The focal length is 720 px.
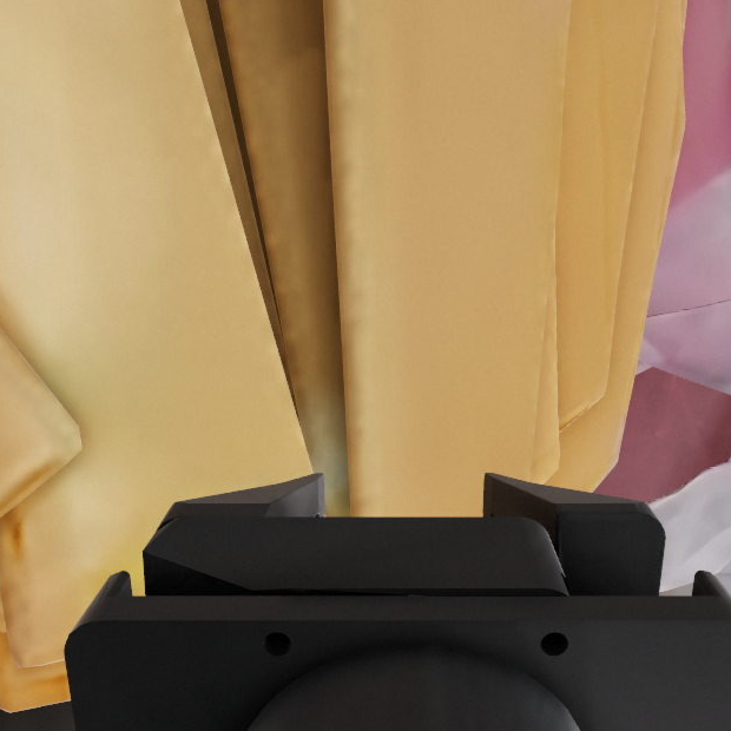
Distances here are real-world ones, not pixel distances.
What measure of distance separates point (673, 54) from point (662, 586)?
16.78 inches

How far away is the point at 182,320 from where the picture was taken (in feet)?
0.85

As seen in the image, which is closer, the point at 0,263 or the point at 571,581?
the point at 571,581

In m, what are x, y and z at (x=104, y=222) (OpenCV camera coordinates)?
(-0.086, -0.047, 0.240)

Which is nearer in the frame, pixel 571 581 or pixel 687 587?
pixel 571 581

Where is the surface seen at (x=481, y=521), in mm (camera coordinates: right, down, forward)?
(21, 28, 127)

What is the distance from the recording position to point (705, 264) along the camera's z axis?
0.52 meters

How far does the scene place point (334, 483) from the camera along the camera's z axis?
32.7cm

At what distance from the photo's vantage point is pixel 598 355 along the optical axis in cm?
40.6

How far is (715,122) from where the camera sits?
1.608ft

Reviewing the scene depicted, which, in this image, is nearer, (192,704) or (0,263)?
(192,704)

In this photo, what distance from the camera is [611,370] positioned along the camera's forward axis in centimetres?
43.0

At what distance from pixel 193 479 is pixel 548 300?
195 millimetres

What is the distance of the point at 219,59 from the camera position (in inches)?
11.34

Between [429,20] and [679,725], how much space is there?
24.6 cm

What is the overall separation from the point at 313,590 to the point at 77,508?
175 mm

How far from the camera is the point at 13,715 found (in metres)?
0.97

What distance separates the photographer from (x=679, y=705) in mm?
106

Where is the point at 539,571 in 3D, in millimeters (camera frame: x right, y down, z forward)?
(27, 32, 111)

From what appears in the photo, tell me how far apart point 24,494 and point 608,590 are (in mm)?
194

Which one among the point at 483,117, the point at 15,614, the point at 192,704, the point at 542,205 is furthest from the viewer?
the point at 542,205

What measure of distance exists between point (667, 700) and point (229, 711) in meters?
0.07

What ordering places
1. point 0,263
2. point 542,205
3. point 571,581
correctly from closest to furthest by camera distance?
point 571,581 → point 0,263 → point 542,205
